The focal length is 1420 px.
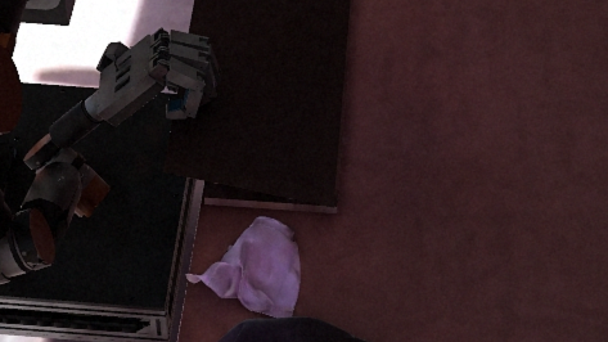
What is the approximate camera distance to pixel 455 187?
7.317 ft

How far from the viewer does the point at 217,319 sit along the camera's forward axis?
2.073 metres

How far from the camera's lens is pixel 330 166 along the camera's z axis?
7.293 feet

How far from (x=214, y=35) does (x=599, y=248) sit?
70.8 cm

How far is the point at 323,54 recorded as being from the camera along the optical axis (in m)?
2.362

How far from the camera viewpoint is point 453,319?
2079 millimetres

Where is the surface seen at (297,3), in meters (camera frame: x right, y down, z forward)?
(-0.011, -0.286, 2.419)

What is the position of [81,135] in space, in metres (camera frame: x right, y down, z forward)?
(-0.349, -0.056, 2.242)

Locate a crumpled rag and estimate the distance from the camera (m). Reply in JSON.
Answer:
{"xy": [271, 271], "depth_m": 2.109}

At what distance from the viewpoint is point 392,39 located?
242.6 centimetres

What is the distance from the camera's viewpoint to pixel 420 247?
2.158m

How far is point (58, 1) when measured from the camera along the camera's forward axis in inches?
81.94

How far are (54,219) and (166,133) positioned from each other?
2.451 feet

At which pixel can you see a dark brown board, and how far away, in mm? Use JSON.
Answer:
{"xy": [219, 194], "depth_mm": 2191}

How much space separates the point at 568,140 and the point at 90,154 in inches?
39.03

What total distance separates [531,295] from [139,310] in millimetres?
808
